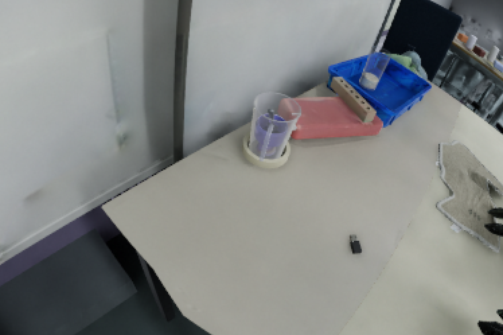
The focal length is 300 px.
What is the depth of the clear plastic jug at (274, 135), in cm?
58.2
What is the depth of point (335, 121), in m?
0.67
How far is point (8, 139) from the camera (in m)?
0.43
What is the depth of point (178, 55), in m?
0.48
